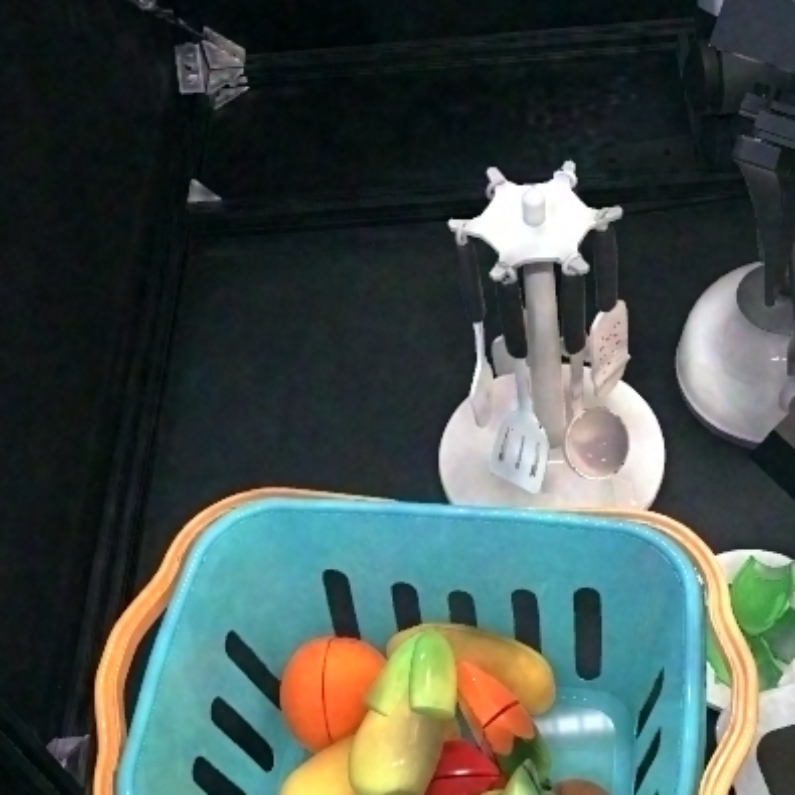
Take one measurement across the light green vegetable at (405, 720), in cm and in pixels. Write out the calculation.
True span ≈ 3.9 cm
Edge pixels: (366, 707), (444, 733)
Span in the image = sqrt((444 - 366)^2 + (733 - 707)^2) = 82 px
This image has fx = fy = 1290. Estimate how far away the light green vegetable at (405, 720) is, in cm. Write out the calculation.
Depth = focal length * true span / span in the image = 1290 * 3.9 / 82 = 61.4 cm
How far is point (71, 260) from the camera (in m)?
0.753
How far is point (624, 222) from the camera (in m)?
0.899
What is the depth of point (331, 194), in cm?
91.0
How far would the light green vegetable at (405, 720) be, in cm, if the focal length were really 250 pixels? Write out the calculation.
Depth = focal length * true span / span in the image = 250 * 3.9 / 82 = 11.9 cm
